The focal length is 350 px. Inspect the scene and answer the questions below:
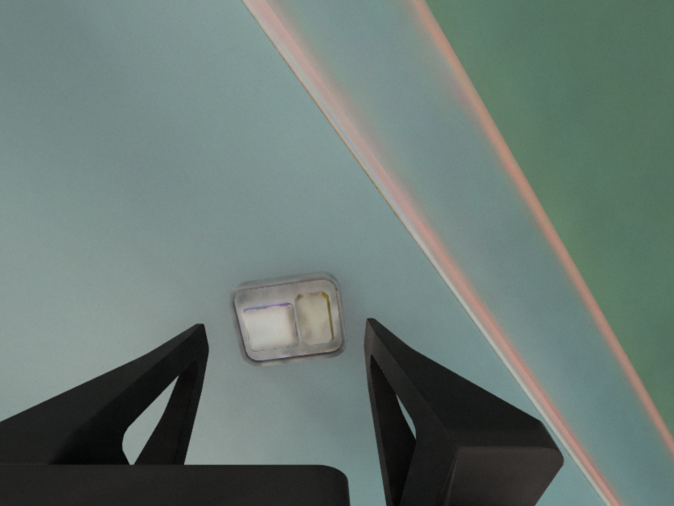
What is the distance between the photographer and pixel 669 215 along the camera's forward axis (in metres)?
0.149

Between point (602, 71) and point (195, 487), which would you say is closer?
point (195, 487)

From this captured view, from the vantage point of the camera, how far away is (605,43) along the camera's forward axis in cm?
13.2

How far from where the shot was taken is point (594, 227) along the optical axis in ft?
0.483

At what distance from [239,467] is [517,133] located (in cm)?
13.7

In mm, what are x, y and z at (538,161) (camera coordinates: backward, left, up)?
(-139, -71, 30)

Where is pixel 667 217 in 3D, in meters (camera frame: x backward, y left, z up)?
(-0.149, -0.124, 0.010)

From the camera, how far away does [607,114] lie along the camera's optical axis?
0.137 metres

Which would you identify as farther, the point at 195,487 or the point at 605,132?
the point at 605,132

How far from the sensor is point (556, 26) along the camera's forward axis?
0.129 metres

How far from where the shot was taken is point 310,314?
136 mm

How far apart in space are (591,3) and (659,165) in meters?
0.061

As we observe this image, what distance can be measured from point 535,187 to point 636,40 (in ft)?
0.166

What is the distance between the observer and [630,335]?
0.528 feet

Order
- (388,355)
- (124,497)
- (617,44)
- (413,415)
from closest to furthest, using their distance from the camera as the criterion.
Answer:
(124,497) → (413,415) → (388,355) → (617,44)

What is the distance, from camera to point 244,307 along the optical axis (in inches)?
5.30

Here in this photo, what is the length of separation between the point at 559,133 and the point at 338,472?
136 millimetres
